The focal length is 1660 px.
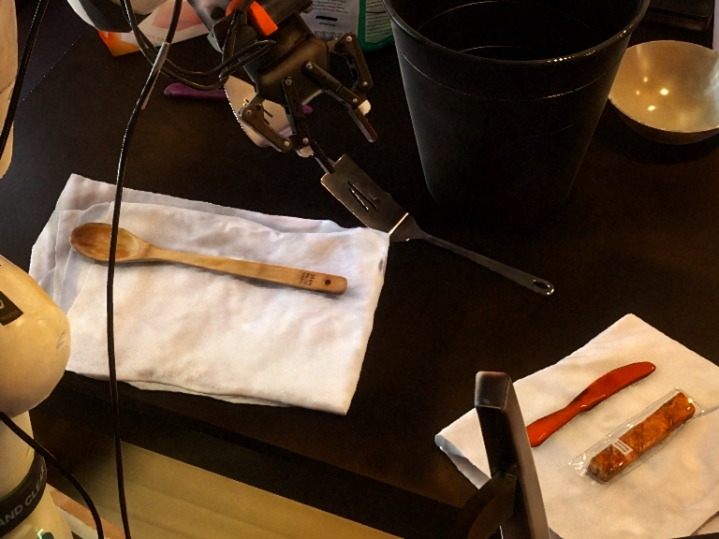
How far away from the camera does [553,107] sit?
1.66m

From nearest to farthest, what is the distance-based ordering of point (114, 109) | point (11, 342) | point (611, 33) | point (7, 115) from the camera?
point (7, 115) < point (11, 342) < point (611, 33) < point (114, 109)

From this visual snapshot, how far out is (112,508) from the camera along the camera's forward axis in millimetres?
2480

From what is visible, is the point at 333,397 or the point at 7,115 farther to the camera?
the point at 333,397

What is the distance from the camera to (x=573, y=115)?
168.3 cm

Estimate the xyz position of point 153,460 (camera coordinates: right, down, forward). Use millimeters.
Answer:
(-317, 294, 2543)

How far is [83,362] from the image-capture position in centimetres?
166.6

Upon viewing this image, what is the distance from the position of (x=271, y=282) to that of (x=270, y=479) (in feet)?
0.67

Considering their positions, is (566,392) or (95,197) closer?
(566,392)

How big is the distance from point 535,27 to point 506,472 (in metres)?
0.71

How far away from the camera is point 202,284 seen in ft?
5.69

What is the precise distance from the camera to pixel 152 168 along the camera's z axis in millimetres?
1886

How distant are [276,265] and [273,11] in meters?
0.33

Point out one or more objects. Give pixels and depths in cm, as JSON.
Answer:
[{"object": "metal turner", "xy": [345, 167], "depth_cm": 182.0}, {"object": "black chair", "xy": [509, 455], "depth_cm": 128.0}, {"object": "wooden spoon", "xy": [147, 251], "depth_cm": 175.6}, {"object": "brown snack bar", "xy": [606, 472], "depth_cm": 153.4}]

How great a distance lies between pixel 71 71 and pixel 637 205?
69.9 cm

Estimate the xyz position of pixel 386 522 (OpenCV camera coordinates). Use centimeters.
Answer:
(2.7, 25.3, 165.5)

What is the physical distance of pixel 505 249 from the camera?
1795 millimetres

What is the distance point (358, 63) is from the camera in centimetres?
162.6
